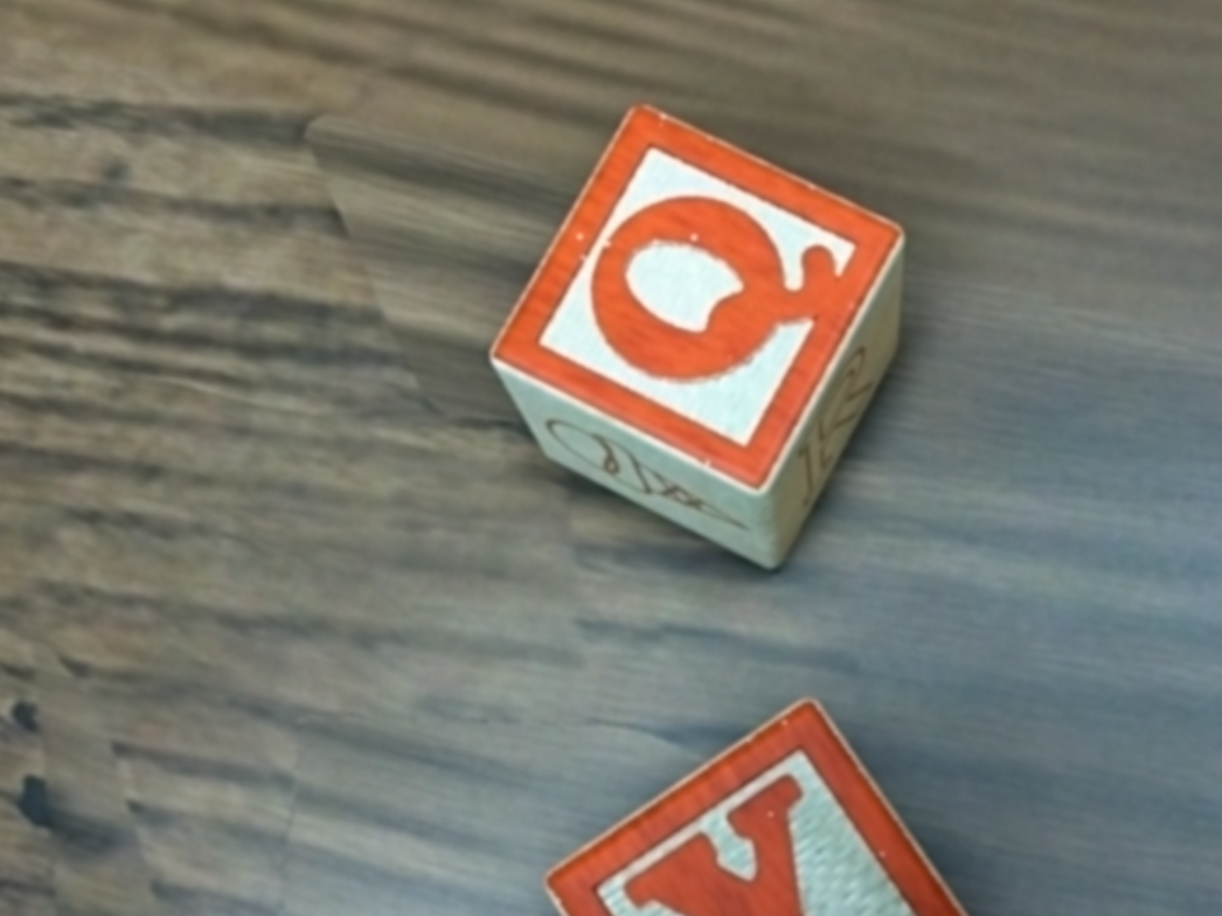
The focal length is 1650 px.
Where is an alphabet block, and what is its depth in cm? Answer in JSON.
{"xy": [715, 374], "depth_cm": 15.4}
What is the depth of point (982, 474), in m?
0.184
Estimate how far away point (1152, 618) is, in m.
0.180
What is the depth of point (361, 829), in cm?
18.0
